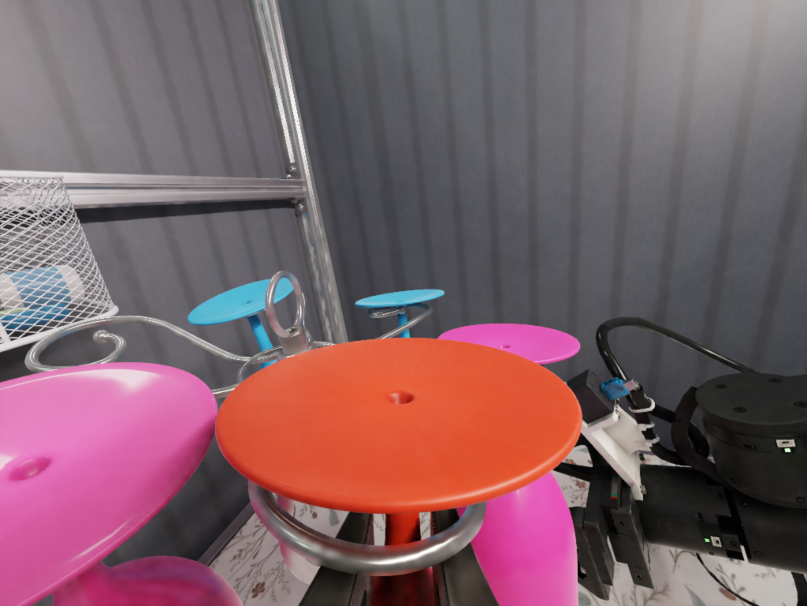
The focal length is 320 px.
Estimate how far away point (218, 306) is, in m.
0.239
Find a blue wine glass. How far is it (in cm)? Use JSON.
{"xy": [228, 304], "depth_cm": 24.1}
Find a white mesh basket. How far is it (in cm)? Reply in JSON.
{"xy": [6, 343], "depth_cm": 19.0}
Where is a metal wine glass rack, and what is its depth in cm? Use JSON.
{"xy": [420, 553], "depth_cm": 5.6}
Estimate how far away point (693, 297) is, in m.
0.446
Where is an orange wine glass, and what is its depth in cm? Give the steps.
Position in the image: (309, 443)
Endpoints: (216, 441), (576, 441)
Apparent size = 576 - 216 = 360 px
Actual size ≈ 5.7 cm
Distance from the camera = focal length · actual size / apparent size = 320 · 5.7 / 360 = 5.1 cm
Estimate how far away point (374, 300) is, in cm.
28.2
